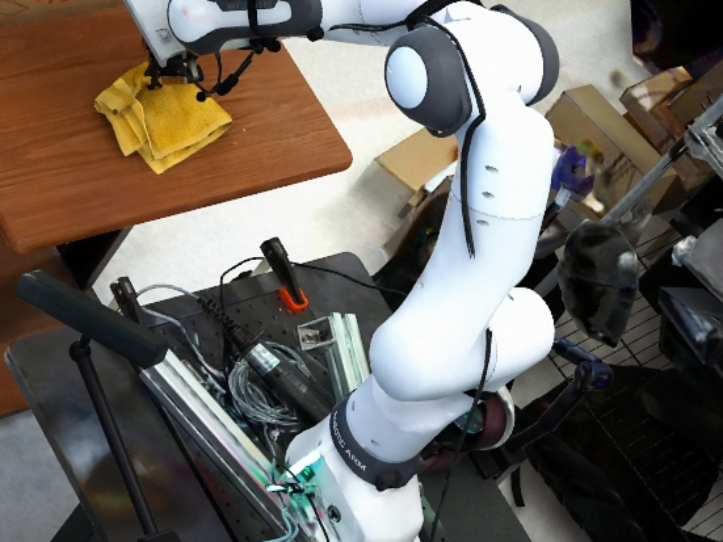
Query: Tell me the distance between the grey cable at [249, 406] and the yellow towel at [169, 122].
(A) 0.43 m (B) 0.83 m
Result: A
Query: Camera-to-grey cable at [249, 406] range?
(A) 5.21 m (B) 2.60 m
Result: B
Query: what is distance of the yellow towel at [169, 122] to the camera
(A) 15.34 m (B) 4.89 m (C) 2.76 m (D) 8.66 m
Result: C
